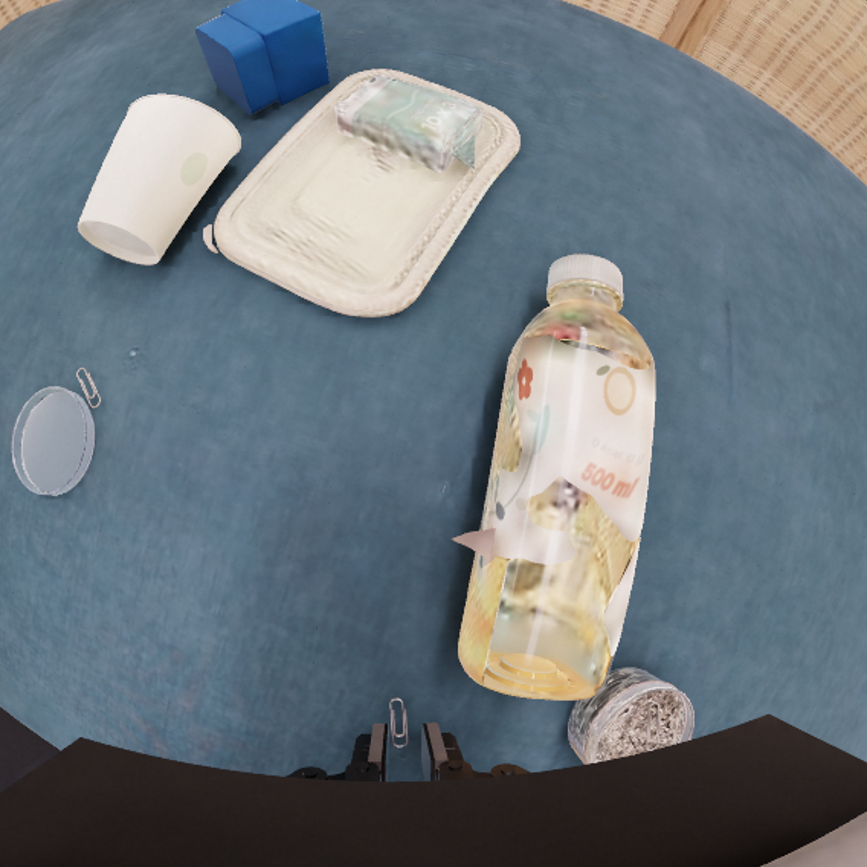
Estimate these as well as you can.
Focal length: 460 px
Q: Say how the jaws should travel, in their own frame, to arrive at the white rectangular container lid near (341, 220).
A: left: 3.3 centimeters, then up: 25.8 centimeters, then forward: 2.2 centimeters
Q: How far is the clear round lid near (45, 443) from me, looking through this camera?
A: 21.1 centimeters
Q: The surface at (405, 770): how far in front of the fingers, along the direction the hand points?
A: 2.6 centimeters
Q: How far sideways must you move the gripper to be aligned with the clear round lid near (45, 443)?
A: left: 20.3 centimeters
